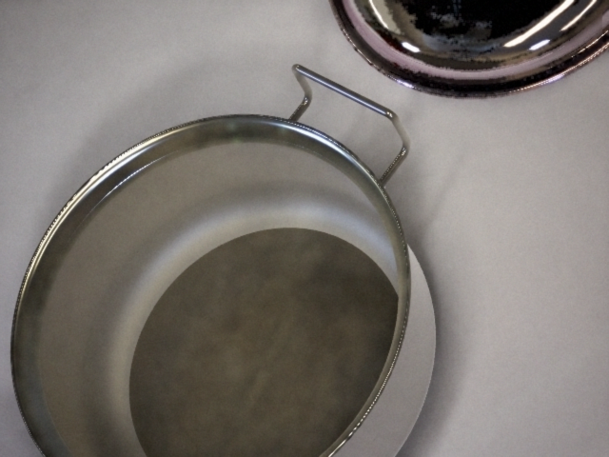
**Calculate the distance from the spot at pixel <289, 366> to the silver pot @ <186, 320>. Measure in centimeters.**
3.2

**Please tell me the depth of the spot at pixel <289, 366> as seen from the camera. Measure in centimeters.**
55.7

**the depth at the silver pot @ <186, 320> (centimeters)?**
57.3

